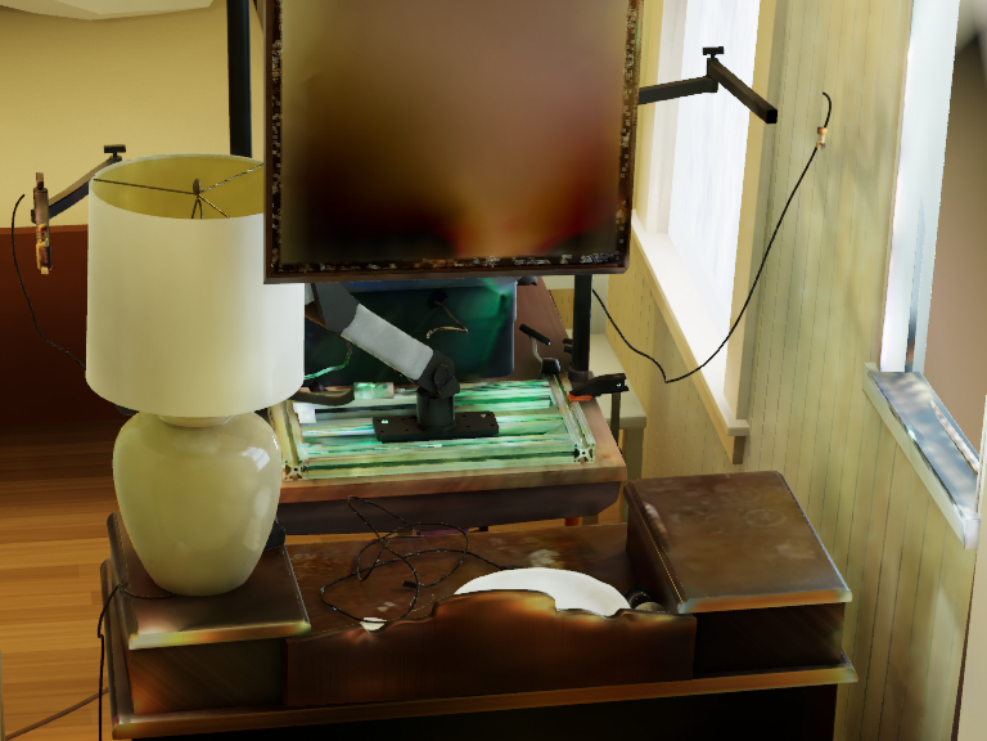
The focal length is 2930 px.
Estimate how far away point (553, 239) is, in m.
3.72
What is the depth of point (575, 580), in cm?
424.5
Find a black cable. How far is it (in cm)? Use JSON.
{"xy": [414, 585], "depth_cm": 427.7}
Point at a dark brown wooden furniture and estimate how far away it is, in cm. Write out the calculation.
Pixel: (180, 646)
Opposite edges: (124, 665), (308, 616)
Size in pixels = √((308 - 124)² + (665 - 616)²) = 190 px
Physical size ≈ 25.5 cm
Distance = focal length · physical size / size in pixels = 2930 · 25.5 / 190 = 393.2 cm
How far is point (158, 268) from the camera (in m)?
3.74
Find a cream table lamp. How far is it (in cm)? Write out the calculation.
Pixel: (195, 499)
Opposite edges: (118, 503), (277, 503)
Size in pixels = 277 - 118 = 159 px
Physical size ≈ 21.4 cm
Distance = focal length · physical size / size in pixels = 2930 · 21.4 / 159 = 394.4 cm
